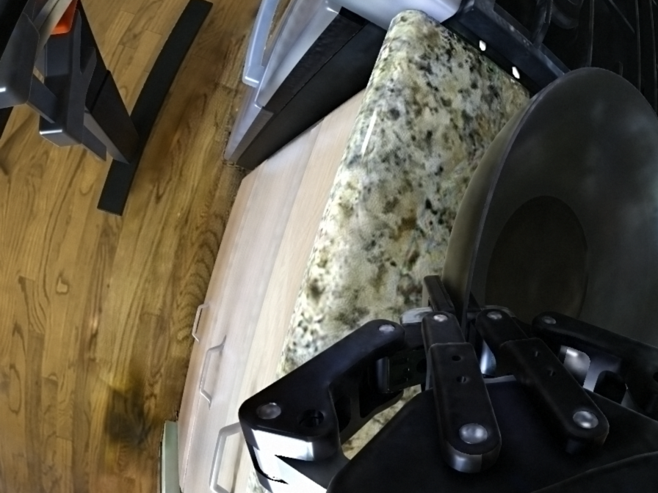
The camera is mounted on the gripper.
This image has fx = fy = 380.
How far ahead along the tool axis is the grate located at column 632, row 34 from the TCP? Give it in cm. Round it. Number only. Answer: 22
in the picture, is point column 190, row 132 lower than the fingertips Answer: no
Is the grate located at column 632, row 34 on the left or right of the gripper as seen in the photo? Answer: right
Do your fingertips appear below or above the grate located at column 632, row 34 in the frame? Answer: below
